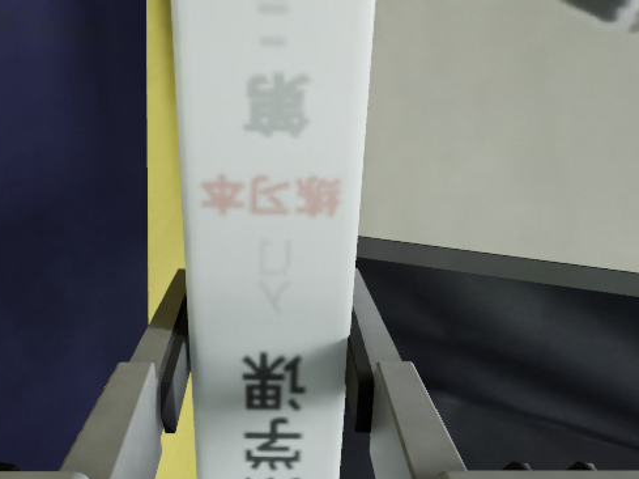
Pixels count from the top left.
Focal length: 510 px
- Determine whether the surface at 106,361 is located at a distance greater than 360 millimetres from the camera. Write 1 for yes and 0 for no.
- 0
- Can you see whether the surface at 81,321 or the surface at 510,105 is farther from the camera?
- The surface at 510,105
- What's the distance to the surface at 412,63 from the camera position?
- Approx. 291 millimetres
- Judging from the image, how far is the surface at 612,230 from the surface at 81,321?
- Approx. 309 millimetres
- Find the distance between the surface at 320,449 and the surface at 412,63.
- Approx. 231 millimetres
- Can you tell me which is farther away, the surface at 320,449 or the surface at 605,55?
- The surface at 605,55
